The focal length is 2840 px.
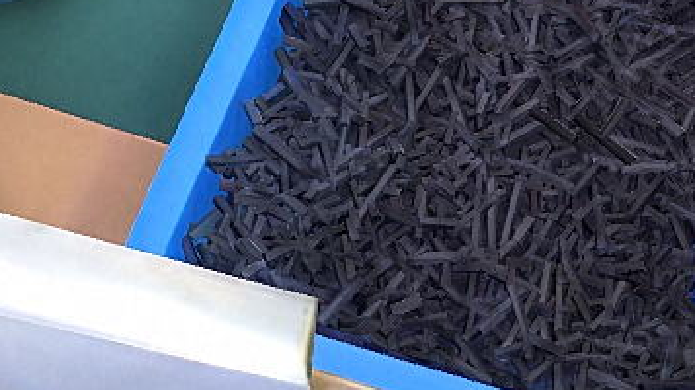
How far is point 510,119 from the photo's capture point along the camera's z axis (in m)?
0.696

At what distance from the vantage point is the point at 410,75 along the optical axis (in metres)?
0.699

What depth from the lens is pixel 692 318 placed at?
67.0 cm

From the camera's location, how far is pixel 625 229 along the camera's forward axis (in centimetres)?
68.8

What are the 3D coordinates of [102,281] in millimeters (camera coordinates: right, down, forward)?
(-43, 15, 498)

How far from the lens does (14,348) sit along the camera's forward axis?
0.491 m

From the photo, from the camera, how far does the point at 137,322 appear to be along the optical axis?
493 mm

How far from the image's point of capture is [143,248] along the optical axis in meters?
0.674

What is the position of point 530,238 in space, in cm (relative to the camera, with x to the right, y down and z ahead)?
(4.4, 1.1, 68.0)

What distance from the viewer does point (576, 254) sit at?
0.680 meters

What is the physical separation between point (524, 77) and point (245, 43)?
0.228 ft

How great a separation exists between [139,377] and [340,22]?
231 millimetres

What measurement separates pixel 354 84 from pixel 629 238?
0.253ft

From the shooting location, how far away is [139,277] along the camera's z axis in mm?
501

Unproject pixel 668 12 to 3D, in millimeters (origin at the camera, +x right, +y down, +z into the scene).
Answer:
(80, -46, 710)
